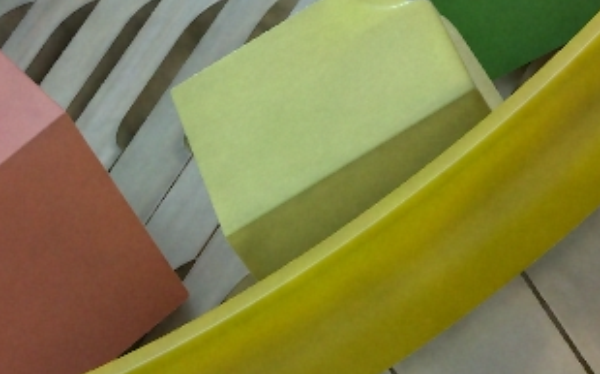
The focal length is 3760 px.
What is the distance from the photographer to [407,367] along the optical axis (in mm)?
425

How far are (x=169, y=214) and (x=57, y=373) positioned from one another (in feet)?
0.109

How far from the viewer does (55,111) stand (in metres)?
0.482

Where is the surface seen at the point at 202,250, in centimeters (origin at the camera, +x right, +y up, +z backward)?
(-1.3, -0.9, -50.6)

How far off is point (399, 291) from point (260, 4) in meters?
0.131

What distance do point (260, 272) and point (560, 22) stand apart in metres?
0.071

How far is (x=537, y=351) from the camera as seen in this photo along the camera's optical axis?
42.9cm

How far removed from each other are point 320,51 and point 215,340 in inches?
2.14

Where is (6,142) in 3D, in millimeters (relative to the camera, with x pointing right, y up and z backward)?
(-38, 6, -482)

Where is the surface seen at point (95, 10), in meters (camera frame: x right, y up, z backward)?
(-0.031, 0.027, -0.567)

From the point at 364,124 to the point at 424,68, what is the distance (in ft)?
0.033

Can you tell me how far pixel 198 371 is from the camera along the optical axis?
420 millimetres

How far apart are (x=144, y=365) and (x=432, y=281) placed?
34 mm

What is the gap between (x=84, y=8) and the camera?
0.570 metres

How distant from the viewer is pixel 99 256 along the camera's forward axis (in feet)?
1.609

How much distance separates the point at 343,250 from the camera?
16.41 inches

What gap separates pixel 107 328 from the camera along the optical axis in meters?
0.495

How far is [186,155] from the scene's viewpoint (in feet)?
1.719
